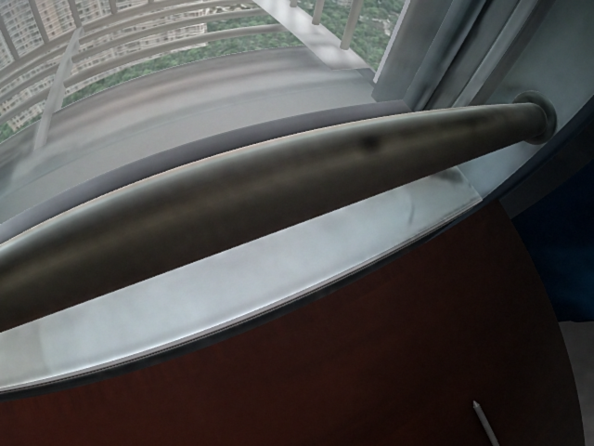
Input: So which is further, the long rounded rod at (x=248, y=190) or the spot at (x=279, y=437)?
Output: spot at (x=279, y=437)
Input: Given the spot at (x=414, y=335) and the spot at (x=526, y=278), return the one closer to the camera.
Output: spot at (x=414, y=335)
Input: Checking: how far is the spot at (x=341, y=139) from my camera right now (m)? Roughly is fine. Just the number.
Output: 0.10
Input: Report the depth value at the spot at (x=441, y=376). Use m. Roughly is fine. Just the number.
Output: 0.20
